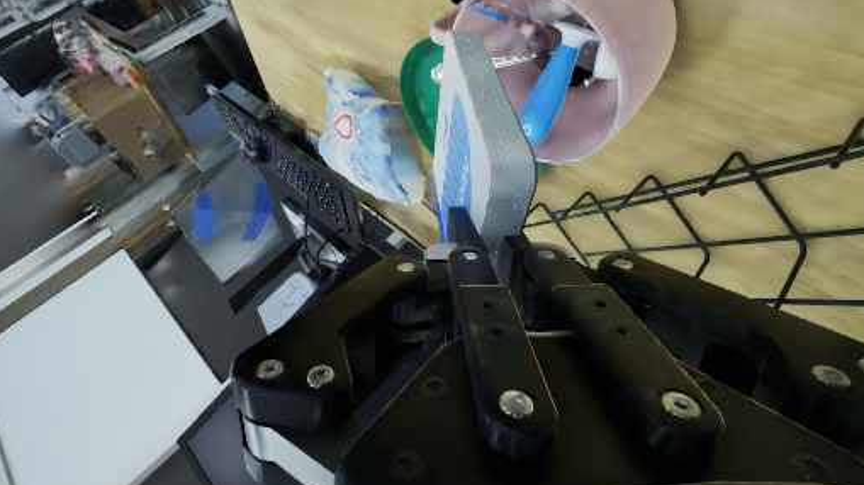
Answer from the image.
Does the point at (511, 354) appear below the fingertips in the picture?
yep

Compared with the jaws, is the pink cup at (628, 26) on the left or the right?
right

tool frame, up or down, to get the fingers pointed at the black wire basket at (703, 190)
down

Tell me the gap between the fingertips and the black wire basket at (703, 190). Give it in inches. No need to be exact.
8 in

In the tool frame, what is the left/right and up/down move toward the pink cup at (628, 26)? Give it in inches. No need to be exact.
4 in to the right, 3 in up

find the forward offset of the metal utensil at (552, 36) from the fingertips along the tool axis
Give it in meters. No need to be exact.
0.20 m

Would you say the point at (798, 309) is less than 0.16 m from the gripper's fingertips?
nope

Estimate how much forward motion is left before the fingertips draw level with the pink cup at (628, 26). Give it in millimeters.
108 mm

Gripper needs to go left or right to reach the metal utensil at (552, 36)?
right

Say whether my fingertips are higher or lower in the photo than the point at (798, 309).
higher

